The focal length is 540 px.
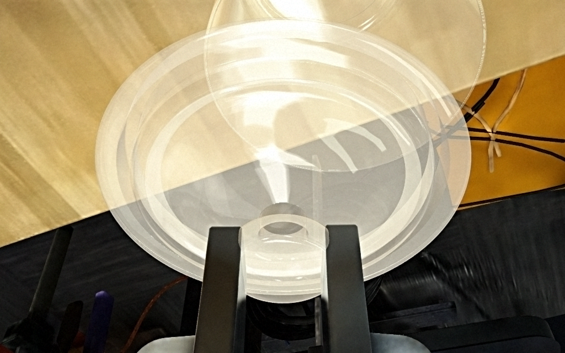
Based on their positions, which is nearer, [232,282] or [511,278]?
[232,282]

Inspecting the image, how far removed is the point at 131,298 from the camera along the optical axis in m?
1.628

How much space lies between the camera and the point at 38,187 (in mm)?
332

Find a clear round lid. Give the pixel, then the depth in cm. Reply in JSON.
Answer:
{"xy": [371, 107], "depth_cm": 11.4}

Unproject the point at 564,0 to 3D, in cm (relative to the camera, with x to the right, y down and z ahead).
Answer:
(13.4, -8.4, 25.5)

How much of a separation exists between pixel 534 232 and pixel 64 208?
1.377 m

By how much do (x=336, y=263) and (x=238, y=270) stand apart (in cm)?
2.0

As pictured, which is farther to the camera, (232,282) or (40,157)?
(40,157)

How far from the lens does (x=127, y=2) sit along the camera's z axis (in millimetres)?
254

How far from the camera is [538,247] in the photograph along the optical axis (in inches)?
58.53

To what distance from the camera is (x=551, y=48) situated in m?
0.272

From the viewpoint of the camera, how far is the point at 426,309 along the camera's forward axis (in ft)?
5.214

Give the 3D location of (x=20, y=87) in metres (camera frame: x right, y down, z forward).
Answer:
(-0.139, -0.047, 0.285)

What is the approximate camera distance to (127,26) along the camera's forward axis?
0.861 feet

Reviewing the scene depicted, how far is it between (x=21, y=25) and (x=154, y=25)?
0.211 feet

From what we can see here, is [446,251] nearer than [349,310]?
No

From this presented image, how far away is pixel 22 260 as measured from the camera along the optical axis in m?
1.507

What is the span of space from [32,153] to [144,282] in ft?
4.357
